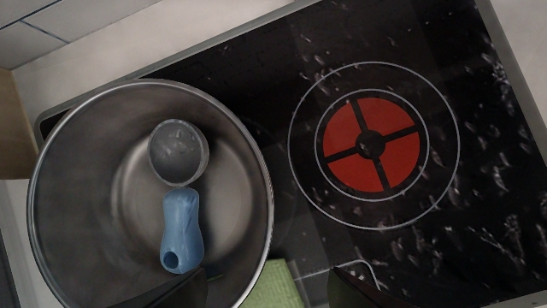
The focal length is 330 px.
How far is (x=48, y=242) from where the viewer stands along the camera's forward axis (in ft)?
0.541

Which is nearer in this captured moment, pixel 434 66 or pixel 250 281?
pixel 250 281

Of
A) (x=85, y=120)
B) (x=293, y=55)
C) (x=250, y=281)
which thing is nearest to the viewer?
(x=250, y=281)

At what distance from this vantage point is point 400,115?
0.587ft

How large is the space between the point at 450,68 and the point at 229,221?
146 mm

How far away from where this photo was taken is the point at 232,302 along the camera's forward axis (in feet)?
0.468

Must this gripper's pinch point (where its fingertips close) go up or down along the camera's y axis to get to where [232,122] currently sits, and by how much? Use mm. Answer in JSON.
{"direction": "up", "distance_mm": 54}

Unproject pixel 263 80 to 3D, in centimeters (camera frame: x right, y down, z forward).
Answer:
(-0.6, -4.2, 19.2)

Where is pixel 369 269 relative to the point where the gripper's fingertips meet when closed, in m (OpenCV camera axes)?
(0.054, 0.021, 0.068)

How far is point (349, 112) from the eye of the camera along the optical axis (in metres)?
0.184

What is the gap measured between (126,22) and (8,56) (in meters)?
0.077

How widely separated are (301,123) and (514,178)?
11.1 cm

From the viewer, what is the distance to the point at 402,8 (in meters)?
0.181

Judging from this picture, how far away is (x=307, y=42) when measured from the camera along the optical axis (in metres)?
0.189

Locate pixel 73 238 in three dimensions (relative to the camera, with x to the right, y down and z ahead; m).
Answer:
(-0.107, 0.045, 0.178)

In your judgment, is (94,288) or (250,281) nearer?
(250,281)

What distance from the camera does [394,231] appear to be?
0.178 m

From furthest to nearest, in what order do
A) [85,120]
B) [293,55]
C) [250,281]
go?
1. [293,55]
2. [85,120]
3. [250,281]

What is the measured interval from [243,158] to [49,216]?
10.2cm

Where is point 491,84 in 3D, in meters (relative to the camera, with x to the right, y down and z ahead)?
(0.112, -0.036, 0.172)

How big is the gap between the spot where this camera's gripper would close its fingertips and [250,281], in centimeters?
3.3

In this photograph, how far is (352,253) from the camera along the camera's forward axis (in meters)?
0.181

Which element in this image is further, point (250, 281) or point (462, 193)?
point (462, 193)

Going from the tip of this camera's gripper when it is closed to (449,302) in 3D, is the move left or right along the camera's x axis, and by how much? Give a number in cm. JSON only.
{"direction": "right", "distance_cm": 9.2}

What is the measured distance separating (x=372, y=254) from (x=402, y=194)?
0.118ft

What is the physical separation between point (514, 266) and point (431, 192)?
53 mm

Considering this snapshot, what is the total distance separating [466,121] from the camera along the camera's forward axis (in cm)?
17.3
